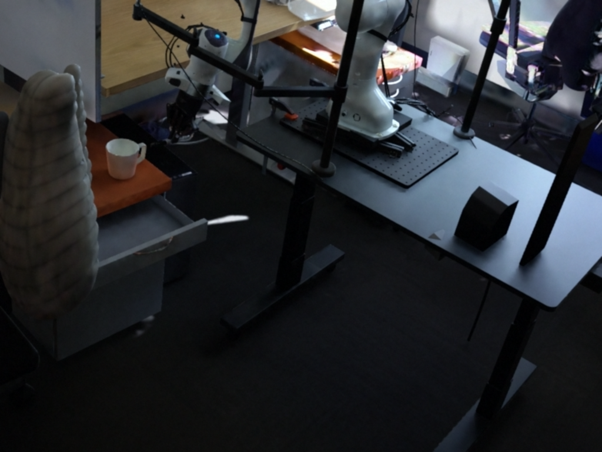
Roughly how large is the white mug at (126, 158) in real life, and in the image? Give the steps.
Physical size ~ 11.9 cm
Opposite edges: (126, 138), (126, 178)
Apparent size = 178 - 138 = 40 px
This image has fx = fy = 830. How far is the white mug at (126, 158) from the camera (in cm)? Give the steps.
Distance from the camera = focal length * physical size / apparent size = 830 * 11.9 / 40 = 246.9 cm
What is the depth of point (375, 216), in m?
2.178
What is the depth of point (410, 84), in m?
3.509
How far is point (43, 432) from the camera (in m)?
2.365
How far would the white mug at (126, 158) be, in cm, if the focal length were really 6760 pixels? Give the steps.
Distance from the camera = focal length * physical size / apparent size = 6760 * 11.9 / 40 = 2011.1 cm
